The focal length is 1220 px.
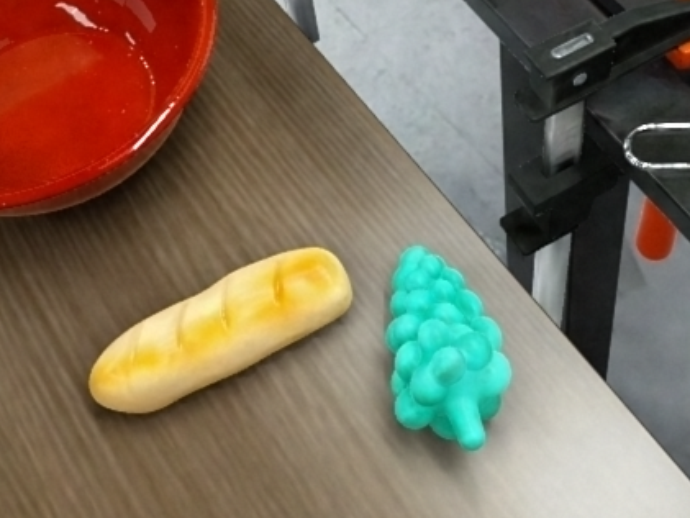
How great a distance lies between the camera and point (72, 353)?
1.559 ft

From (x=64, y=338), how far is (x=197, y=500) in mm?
86

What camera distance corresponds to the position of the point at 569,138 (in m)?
0.504

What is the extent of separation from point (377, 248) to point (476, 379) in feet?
0.284

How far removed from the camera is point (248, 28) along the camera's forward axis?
54.5 cm

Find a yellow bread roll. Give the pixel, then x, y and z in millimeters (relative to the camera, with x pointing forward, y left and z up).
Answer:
[253, 320], at (447, 33, -22)

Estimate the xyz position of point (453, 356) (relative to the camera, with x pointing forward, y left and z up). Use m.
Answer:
(0.404, -0.036, -0.032)

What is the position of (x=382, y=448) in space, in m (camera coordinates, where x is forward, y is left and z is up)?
(0.442, -0.014, -0.067)

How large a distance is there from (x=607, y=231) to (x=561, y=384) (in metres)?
0.421

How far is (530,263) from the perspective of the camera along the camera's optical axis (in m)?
0.930

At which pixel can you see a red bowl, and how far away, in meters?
(54, 112), 0.527 meters

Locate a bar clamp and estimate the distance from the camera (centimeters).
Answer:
(566,82), 45.7 centimeters

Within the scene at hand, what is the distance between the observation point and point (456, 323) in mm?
423

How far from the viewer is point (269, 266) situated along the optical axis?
0.457 metres

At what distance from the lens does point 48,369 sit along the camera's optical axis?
47.3cm

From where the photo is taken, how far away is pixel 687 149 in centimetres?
48.0
